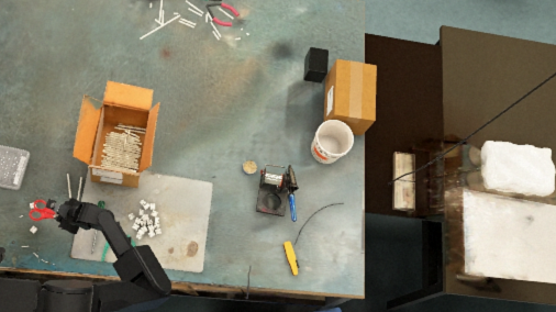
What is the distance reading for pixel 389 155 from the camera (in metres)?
2.711

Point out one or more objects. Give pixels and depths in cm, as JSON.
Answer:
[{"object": "white plastic bucket", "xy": [337, 145], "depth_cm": 257.9}, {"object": "black soldering iron stand", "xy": [273, 191], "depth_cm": 245.4}, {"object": "closed cardboard box", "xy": [352, 89], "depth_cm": 250.1}, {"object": "grey board", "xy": [190, 223], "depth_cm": 236.6}]

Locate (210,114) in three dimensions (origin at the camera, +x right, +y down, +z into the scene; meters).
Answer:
(-0.254, -0.155, 2.521)

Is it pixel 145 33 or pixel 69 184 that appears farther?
pixel 145 33

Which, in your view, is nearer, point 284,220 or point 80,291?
point 80,291

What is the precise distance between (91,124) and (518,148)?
1.682 meters

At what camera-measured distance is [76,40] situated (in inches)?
98.85

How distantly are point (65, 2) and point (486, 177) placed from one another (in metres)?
1.779

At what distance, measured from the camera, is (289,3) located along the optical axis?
2.754 m

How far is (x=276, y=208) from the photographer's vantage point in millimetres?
2449

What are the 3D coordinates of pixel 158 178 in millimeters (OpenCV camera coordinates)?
(-427, 81, 2397)

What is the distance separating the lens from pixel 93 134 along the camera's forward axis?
2231 mm

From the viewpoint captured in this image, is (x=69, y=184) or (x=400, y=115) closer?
(x=69, y=184)

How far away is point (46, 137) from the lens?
2364 mm

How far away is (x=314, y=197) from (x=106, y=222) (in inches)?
31.95

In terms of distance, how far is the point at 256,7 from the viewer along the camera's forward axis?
2.717 meters

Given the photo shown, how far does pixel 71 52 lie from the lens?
249.1 centimetres

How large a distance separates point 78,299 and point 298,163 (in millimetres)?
1116
